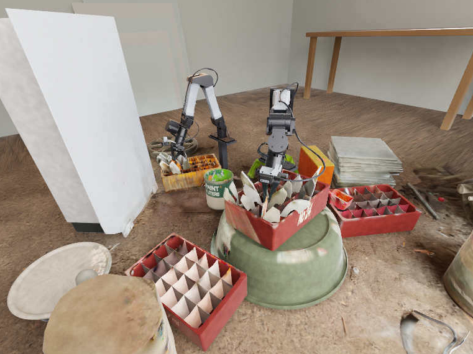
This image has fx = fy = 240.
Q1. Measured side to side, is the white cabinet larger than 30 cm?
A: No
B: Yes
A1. B: Yes

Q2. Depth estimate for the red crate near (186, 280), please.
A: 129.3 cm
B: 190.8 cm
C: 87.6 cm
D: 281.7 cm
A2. C: 87.6 cm

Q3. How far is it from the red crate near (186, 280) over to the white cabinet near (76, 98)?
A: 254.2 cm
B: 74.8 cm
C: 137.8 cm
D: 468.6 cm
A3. B: 74.8 cm

